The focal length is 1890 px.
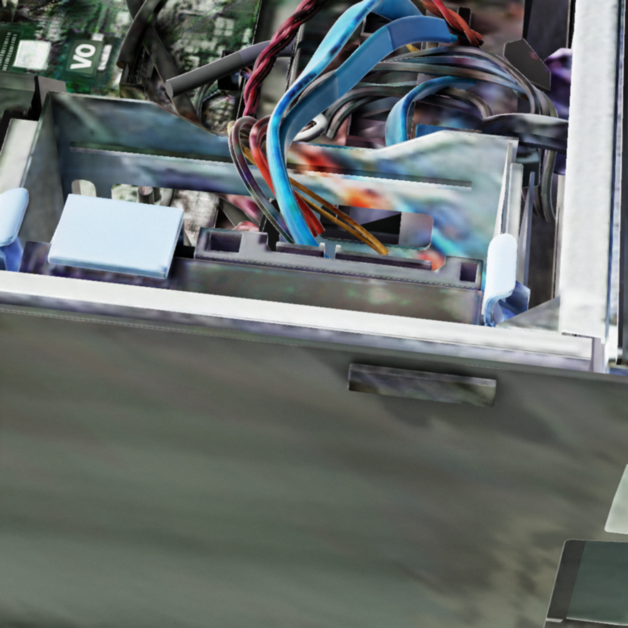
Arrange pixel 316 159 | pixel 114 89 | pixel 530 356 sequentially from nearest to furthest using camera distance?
pixel 530 356, pixel 316 159, pixel 114 89

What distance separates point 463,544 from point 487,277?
7.8cm

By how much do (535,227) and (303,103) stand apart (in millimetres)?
188

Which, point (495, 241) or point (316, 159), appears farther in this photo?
point (316, 159)

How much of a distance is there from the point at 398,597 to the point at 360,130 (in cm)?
14.1

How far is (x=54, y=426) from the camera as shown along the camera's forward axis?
1.416ft

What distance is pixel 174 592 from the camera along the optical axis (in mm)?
487

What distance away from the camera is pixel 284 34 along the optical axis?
0.522 m

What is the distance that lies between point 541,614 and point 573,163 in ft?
0.390

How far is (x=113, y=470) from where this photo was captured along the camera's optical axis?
0.443 m

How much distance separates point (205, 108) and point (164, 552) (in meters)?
0.211

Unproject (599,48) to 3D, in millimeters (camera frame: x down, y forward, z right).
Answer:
(-63, 448, 68)

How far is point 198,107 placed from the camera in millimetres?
634

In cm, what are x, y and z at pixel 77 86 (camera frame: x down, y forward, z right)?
(-7.8, 64.3, -8.0)

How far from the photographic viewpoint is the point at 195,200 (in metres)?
0.613

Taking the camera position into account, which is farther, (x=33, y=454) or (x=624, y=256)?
(x=33, y=454)

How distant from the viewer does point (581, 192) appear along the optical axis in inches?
16.52

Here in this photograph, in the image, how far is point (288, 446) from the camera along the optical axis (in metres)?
0.426

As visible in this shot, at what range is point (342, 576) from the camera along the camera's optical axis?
46.9 cm

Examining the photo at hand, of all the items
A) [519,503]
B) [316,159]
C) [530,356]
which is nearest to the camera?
[530,356]

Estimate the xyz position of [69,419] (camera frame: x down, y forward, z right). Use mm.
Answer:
(24, 428, -55)

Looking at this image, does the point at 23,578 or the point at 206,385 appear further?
the point at 23,578

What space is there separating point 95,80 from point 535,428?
0.286 meters
